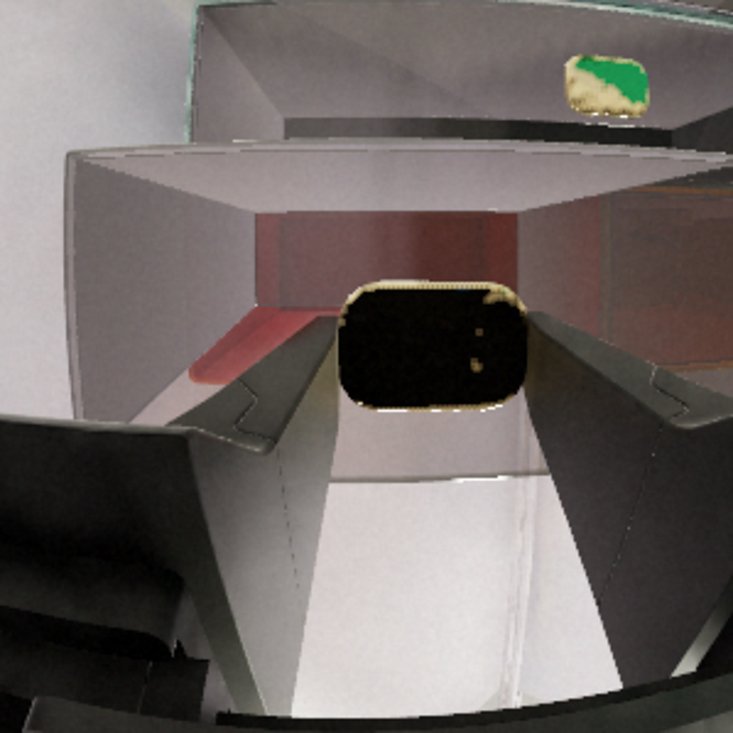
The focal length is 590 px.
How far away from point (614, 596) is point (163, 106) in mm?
395

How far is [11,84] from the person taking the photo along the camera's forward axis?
0.925ft

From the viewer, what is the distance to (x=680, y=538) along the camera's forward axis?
0.062 m

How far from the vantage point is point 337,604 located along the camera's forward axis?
0.569m

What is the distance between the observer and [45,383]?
0.336 meters

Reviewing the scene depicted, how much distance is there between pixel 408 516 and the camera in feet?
2.085

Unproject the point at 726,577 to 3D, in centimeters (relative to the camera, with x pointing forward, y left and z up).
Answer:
(5.3, -3.8, -2.4)

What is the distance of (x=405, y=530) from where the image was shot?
2.087ft

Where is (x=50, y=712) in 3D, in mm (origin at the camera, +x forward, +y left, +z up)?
(32, 21, -25)

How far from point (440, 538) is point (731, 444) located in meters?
0.670

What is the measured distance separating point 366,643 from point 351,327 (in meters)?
0.599

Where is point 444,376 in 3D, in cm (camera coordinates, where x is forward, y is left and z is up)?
(10.7, -1.4, -0.2)

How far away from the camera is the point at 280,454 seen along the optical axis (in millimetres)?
67

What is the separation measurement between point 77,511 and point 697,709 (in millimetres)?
49

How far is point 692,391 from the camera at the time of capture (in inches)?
2.81

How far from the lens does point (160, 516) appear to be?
0.146ft
